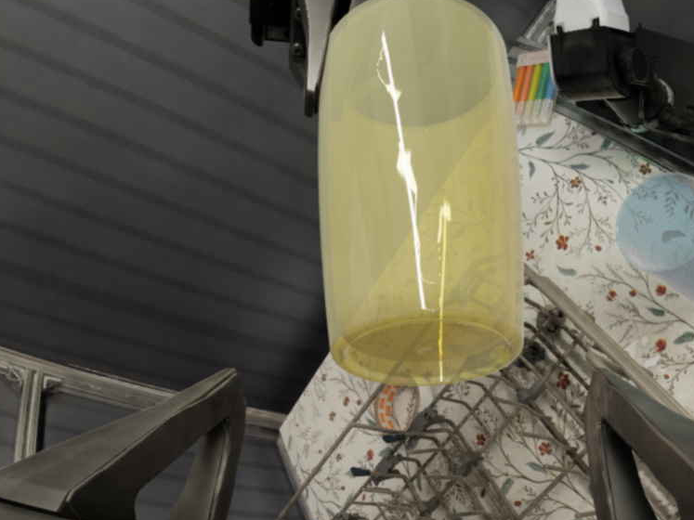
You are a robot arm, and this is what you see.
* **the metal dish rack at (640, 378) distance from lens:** 32 cm
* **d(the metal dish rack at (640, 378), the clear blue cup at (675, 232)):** 18 cm
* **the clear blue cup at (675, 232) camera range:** 43 cm
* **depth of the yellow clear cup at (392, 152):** 16 cm
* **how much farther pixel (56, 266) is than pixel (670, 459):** 63 cm
